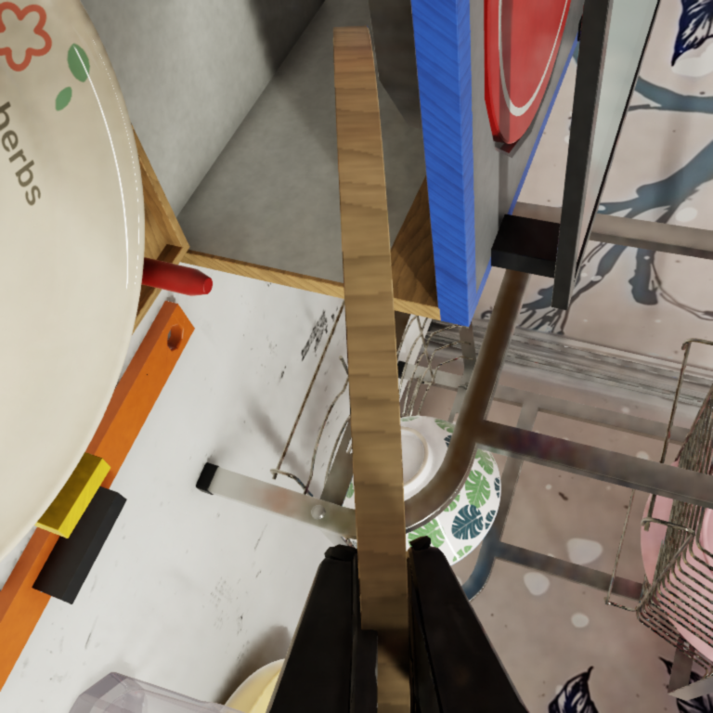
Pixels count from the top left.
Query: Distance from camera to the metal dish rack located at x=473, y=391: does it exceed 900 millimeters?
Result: No
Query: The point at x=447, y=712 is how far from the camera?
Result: 69 millimeters
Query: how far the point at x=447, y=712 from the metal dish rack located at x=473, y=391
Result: 382 millimeters
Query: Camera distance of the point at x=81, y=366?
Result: 262 millimeters
